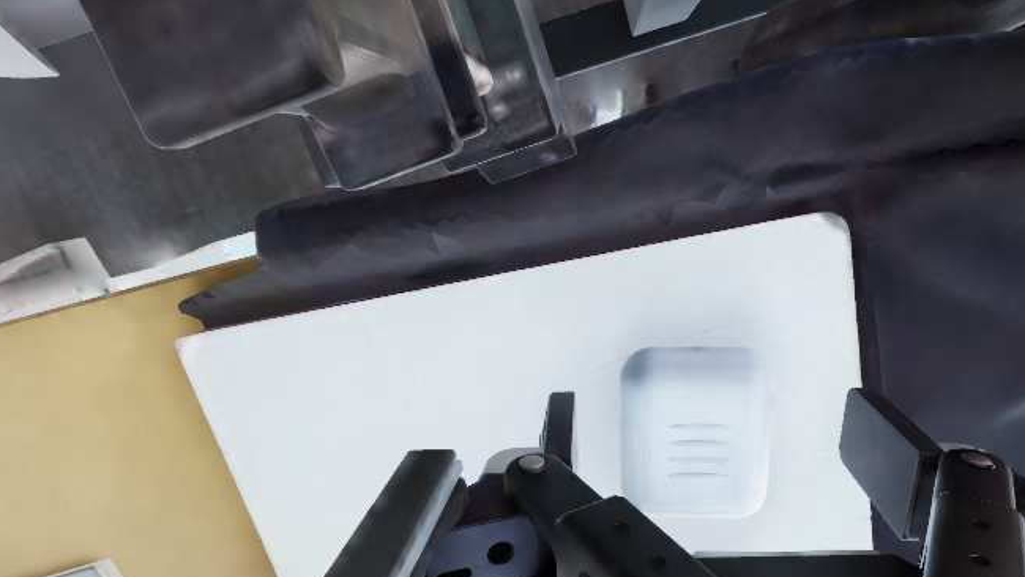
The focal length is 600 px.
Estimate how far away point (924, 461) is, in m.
0.122
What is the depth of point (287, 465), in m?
0.195
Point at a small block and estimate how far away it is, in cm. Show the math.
Location: (694, 405)
Opposite edges: (697, 347), (697, 517)
Size in the image = 517 − 347 = 170 px
Actual size ≈ 4.9 cm
Distance from the camera = focal length × actual size ÷ size in the image = 600 × 4.9 ÷ 170 = 17.3 cm
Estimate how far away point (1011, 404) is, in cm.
18.0
